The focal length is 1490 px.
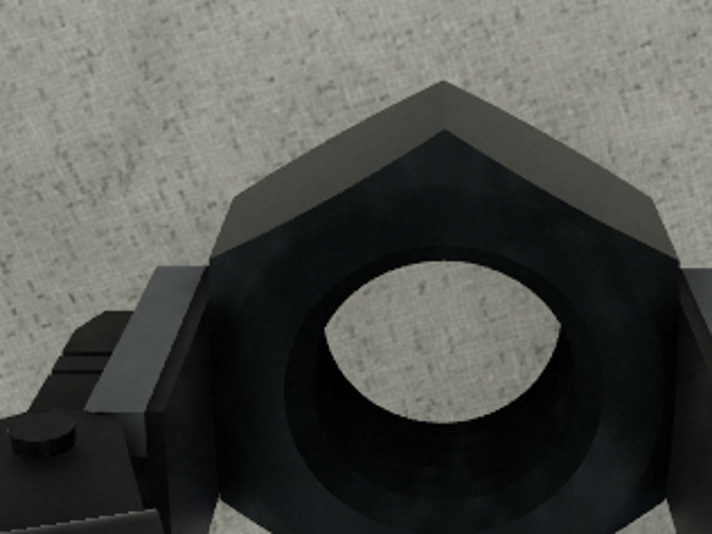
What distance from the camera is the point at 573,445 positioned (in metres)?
0.148

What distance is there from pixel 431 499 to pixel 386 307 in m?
0.087

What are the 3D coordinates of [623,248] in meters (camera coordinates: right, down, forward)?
(0.025, -0.002, 0.140)

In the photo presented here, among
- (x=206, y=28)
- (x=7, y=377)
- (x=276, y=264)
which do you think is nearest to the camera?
(x=276, y=264)

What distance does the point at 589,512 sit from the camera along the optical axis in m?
0.149

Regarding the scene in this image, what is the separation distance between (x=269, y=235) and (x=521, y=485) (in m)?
0.037

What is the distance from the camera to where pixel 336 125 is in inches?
9.03

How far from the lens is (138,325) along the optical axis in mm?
139

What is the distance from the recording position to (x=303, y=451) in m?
0.149

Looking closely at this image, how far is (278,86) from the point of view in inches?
8.96

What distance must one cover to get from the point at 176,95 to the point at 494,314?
0.061m

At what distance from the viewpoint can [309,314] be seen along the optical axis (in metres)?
0.143

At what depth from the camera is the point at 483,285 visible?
0.781 feet

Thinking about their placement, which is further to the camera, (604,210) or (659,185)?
(659,185)

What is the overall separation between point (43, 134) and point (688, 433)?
0.128 metres

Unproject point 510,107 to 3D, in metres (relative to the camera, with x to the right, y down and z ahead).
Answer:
(0.024, -0.025, 0.227)

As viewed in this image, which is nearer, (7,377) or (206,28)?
(206,28)
